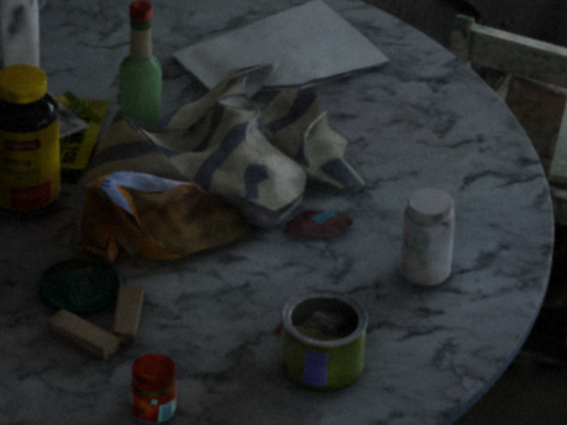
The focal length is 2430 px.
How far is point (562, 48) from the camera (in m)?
3.378
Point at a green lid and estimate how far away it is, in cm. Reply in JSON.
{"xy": [57, 289], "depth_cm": 254.9}
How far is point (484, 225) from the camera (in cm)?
267.3
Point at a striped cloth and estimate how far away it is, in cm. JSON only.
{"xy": [234, 146], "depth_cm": 267.8}
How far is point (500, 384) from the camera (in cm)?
355.9
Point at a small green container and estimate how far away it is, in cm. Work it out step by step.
Position in the image: (319, 365)
Opposite edges: (321, 392), (325, 289)
Size in pixels = √((325 - 321)² + (392 - 289)²) = 103 px
Actual size ≈ 10.6 cm
Distance = focal length × actual size / size in pixels = 2430 × 10.6 / 103 = 250.1 cm
